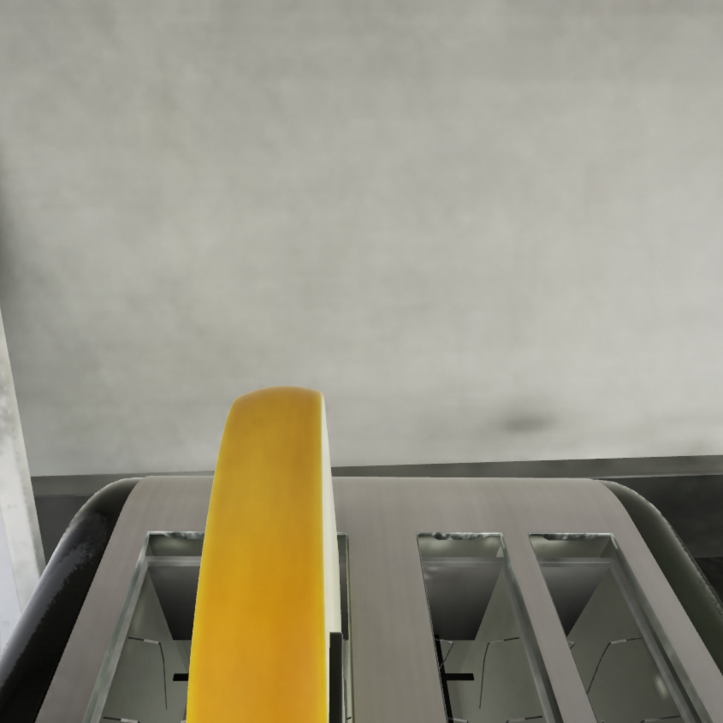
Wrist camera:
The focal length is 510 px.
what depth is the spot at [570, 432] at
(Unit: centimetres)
35.5 centimetres

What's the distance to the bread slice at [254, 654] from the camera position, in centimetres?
7.7 centimetres

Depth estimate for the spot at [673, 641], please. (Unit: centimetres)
18.6 centimetres

